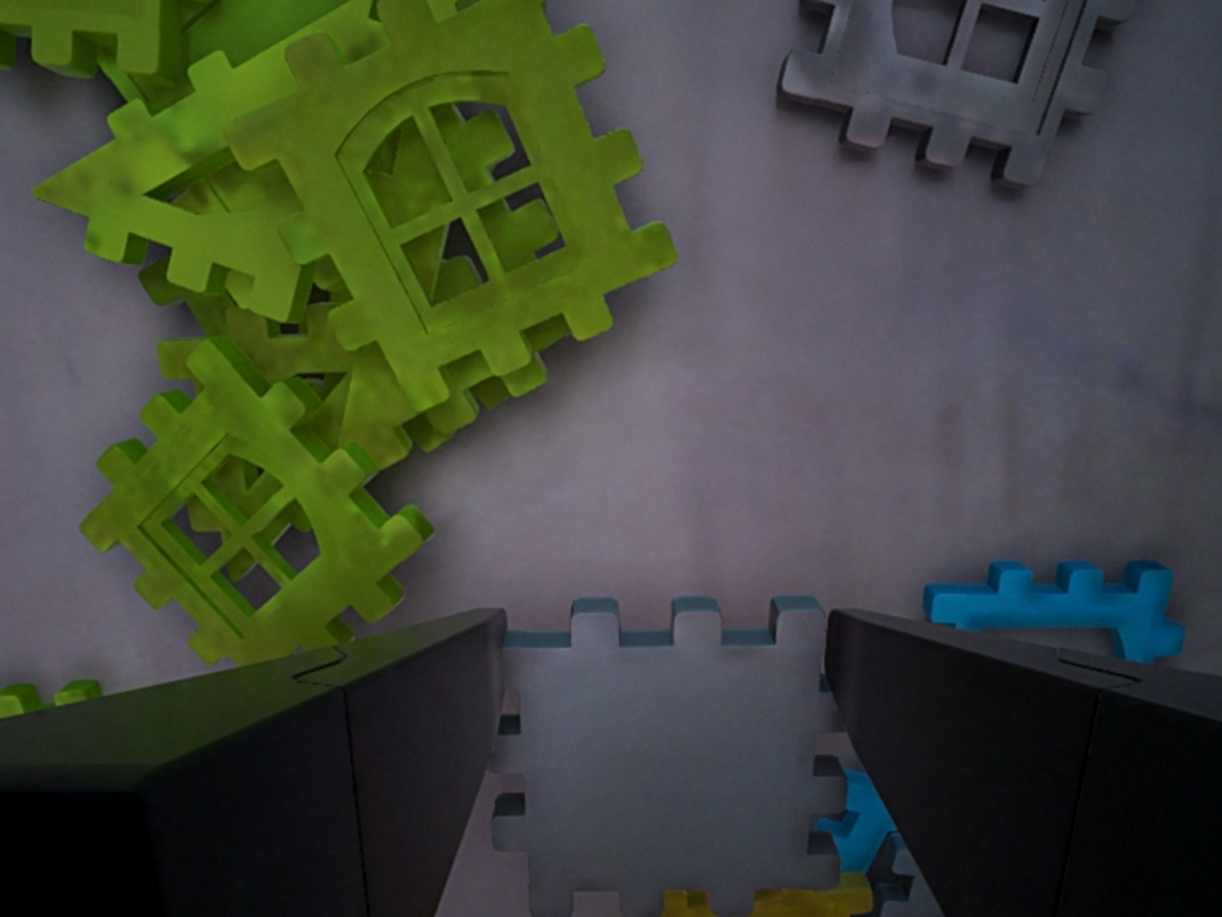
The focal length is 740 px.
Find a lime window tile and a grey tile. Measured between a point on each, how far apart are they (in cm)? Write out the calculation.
Lime window tile: pixel (182, 577), depth ≈ 13.6 cm
Grey tile: pixel (1060, 81), depth ≈ 12.6 cm
Offset in the image plane ≈ 17.7 cm
Depth offset = 13.6 − 12.6 = 1.0 cm
Straight-line distance = √(offset in the image plane² + depth offset²) = √(17.7² + 1.0²) = 17.7 cm
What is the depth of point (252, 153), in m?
0.106
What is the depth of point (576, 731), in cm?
10.8
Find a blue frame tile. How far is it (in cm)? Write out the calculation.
Location: (1140, 615)
Edges: (924, 612), (1164, 612)
Span in the image = 1164 − 924 = 240 px
Actual span ≈ 5.0 cm
Distance = focal length × actual span / span in the image = 740 × 5.0 / 240 = 15.4 cm
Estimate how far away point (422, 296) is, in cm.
11.6
